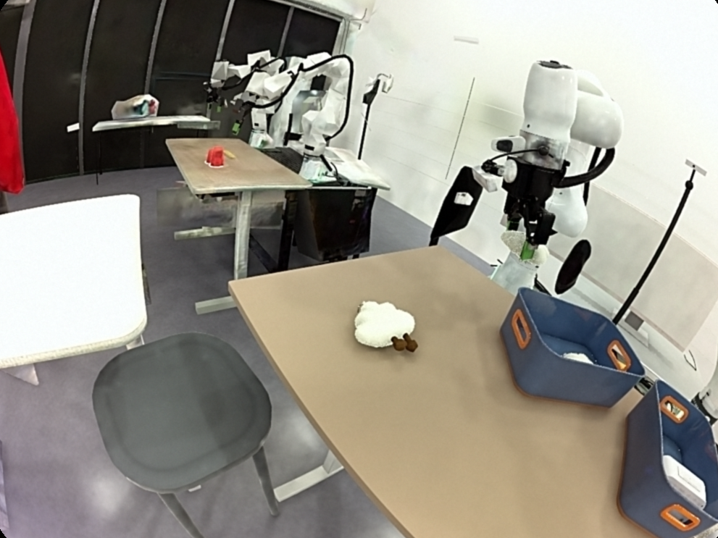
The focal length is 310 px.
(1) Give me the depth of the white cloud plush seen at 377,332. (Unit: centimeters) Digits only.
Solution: 42
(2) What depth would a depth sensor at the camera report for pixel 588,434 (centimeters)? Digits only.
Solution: 35
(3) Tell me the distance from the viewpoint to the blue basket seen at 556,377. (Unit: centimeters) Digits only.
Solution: 38
